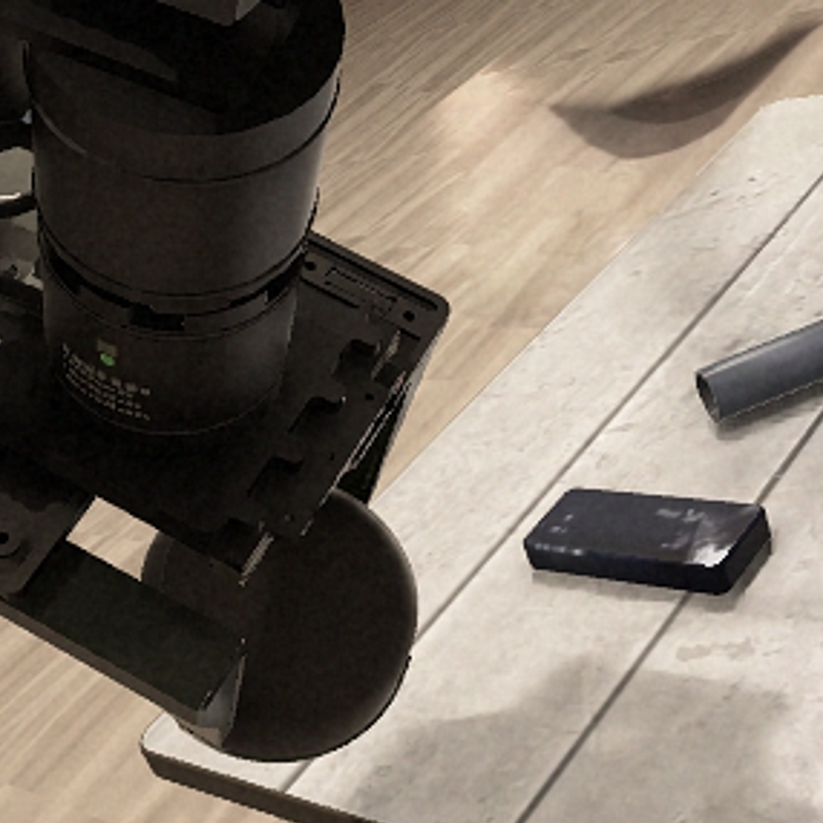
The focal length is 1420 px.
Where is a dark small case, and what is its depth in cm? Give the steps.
Location: (591, 525)
Endpoints: (529, 529), (759, 551)
Span in pixels = sqrt((759 - 529)^2 + (551 - 529)^2) = 231 px
Physical span: about 8.9 cm
Distance from the camera = focal length * physical span / span in pixels = 1420 * 8.9 / 231 = 54.7 cm
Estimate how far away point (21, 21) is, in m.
0.241
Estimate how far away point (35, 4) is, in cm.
24.3
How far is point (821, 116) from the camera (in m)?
0.831
